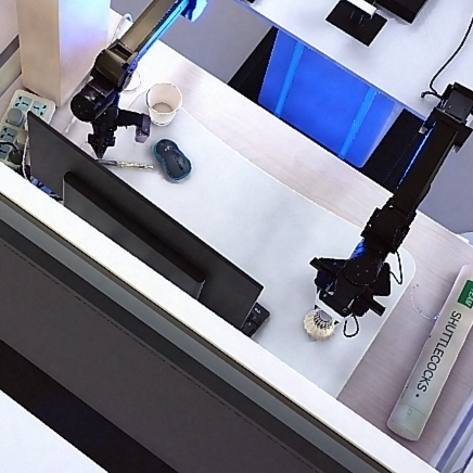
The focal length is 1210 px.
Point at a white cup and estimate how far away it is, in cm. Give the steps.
Position in the image: (157, 99)
Edges: (164, 82), (164, 125)
Span in pixels = 125 - 82 = 43 px
Actual span ≈ 9.8 cm
Distance = focal length × actual span / span in pixels = 1210 × 9.8 / 43 = 275.8 cm
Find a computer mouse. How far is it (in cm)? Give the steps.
Position in the image: (178, 165)
Edges: (158, 141), (185, 176)
Span in pixels = √((185 - 158)² + (176 - 141)²) = 44 px
Actual span ≈ 9.6 cm
Distance = focal length × actual span / span in pixels = 1210 × 9.6 / 44 = 264.0 cm
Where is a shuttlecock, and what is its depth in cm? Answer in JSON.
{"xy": [308, 324], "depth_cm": 245.9}
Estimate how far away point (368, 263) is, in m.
2.237
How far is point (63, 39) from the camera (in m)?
2.466
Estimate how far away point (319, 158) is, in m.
2.702
